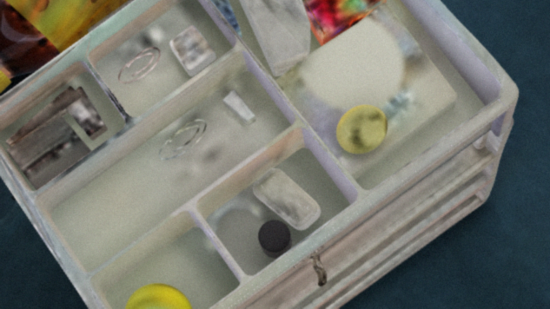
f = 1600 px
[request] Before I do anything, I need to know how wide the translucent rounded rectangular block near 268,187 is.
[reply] 0.016 meters
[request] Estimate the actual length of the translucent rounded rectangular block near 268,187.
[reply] 0.032 meters
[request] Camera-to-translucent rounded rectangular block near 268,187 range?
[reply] 0.742 meters
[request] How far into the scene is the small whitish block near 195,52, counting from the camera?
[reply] 0.765 meters
